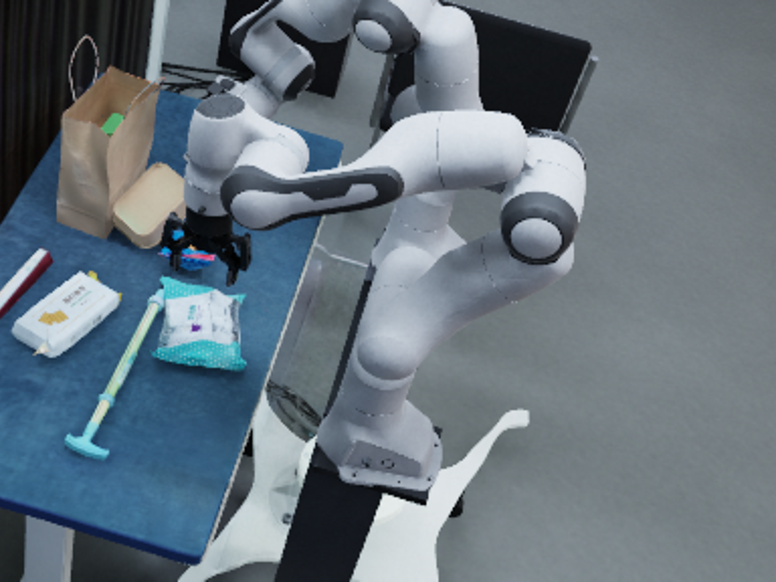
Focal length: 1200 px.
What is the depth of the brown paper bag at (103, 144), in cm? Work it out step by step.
True span ~ 33.1 cm
Endpoints: (84, 232), (120, 70)
Apparent span = sqrt((120 - 84)**2 + (232 - 70)**2) = 166 px
Distance from the camera = focal length * true span / apparent span = 1200 * 33.1 / 166 = 239.3 cm
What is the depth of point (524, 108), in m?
3.063
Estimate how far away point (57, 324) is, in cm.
216.0
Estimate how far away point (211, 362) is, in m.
2.184
